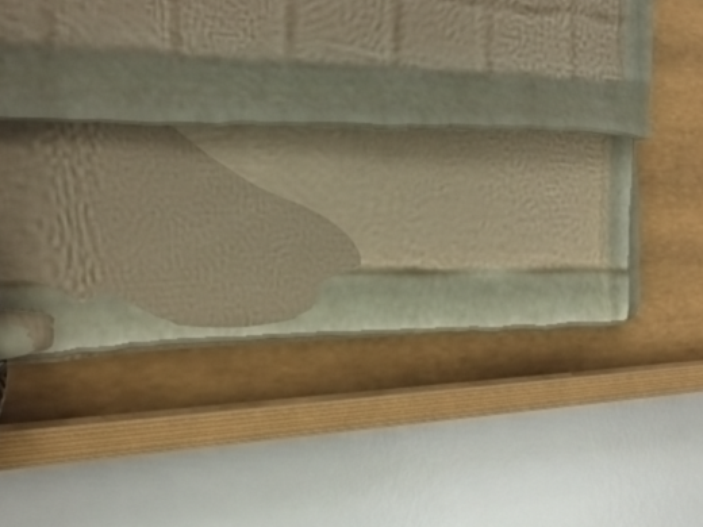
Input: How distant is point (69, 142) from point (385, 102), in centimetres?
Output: Roughly 8 cm.
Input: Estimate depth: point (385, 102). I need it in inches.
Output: Roughly 10 in.
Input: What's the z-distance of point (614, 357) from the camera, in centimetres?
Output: Roughly 30 cm.
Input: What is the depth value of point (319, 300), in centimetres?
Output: Roughly 24 cm.
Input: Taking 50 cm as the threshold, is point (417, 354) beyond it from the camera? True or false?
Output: False.
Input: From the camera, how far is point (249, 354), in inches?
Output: Roughly 10 in.
